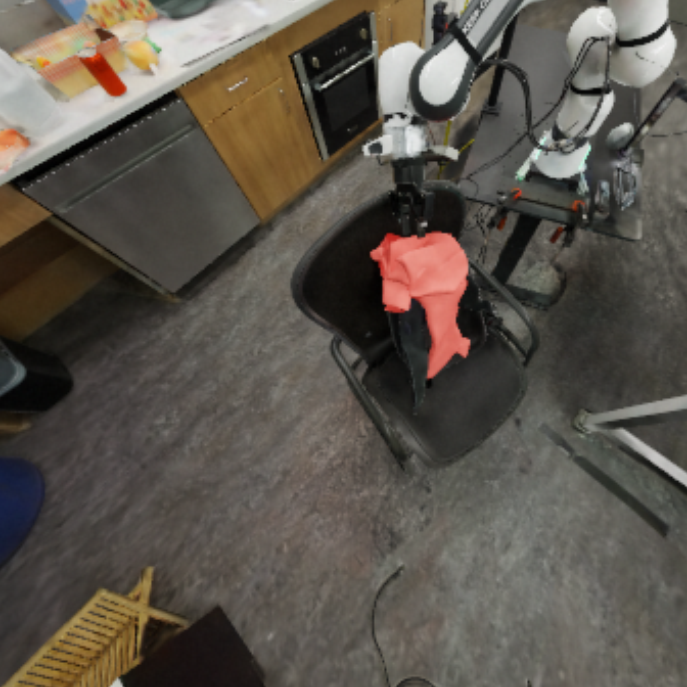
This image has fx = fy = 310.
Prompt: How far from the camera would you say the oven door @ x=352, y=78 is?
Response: 5.3 feet.

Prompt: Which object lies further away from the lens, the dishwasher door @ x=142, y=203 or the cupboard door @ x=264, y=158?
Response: The cupboard door.

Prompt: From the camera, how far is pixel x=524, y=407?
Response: 4.4 feet.

